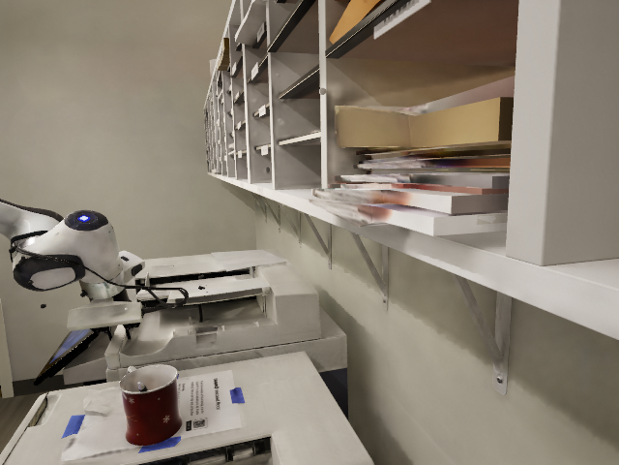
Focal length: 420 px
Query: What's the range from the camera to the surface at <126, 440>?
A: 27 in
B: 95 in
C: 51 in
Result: A
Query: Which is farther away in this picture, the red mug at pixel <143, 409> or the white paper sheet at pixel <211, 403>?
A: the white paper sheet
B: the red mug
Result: A
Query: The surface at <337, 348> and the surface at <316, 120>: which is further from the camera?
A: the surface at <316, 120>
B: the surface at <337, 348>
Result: B
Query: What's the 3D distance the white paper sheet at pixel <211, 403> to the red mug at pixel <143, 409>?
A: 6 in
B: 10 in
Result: A
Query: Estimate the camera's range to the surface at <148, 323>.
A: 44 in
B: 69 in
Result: A
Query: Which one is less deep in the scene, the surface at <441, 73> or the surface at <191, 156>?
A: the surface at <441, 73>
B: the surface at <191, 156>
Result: A
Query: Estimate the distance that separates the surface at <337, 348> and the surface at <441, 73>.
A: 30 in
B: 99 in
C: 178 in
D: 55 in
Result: A
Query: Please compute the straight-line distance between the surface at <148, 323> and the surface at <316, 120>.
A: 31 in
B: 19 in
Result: A
